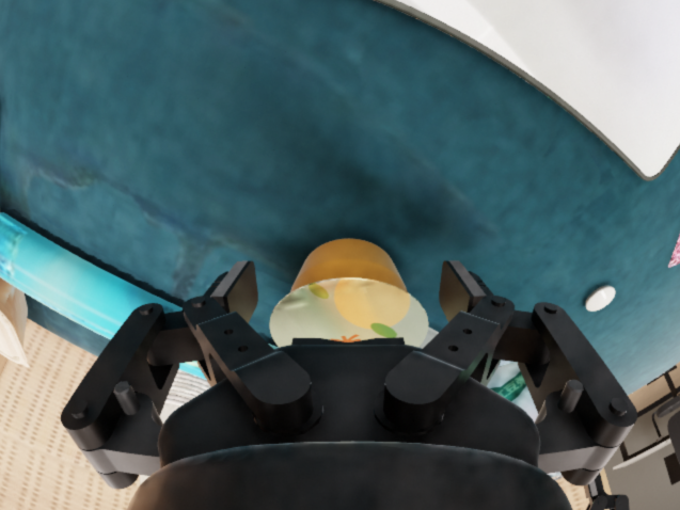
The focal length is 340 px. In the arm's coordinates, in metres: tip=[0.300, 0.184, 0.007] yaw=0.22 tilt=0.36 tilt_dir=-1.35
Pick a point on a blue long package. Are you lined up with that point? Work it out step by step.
Blue long package: pixel (89, 296)
Going straight down, the gripper lands at: (348, 257)
Gap right in the picture ≈ -0.172 m
Gap up in the picture ≈ -0.025 m
Picture right, in the arm's axes = (cos(yaw), sin(yaw)) = (cos(0.22), sin(0.22)) = (0.976, 0.218)
Picture up, in the arm's axes = (-sin(yaw), cos(yaw)) = (-0.218, 0.976)
Move = gap right × picture right + gap up × picture up = -0.172 × (0.976, 0.218) + (-0.025) × (-0.218, 0.976) = (-0.162, -0.062) m
New position = tip + move = (0.300, 0.184) + (-0.162, -0.062) = (0.138, 0.122) m
Length of the move = √((-0.162)² + (-0.062)²) = 0.173 m
Lined up (within 0.02 m)? 0.173 ≥ 0.02, so no
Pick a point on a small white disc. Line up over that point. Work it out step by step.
Small white disc: pixel (606, 290)
Going straight down, the gripper lands at: (348, 257)
Gap right in the picture ≈ 0.204 m
Gap up in the picture ≈ -0.051 m
Picture right, in the arm's axes = (cos(yaw), sin(yaw)) = (cos(0.22), sin(0.22)) = (0.976, 0.218)
Picture up, in the arm's axes = (-sin(yaw), cos(yaw)) = (-0.218, 0.976)
Move = gap right × picture right + gap up × picture up = 0.204 × (0.976, 0.218) + (-0.051) × (-0.218, 0.976) = (0.210, -0.005) m
New position = tip + move = (0.300, 0.184) + (0.210, -0.005) = (0.510, 0.179) m
Length of the move = √(0.210² + (-0.005)²) = 0.210 m
Lined up before the move (within 0.02 m)? 0.210 ≥ 0.02, so no
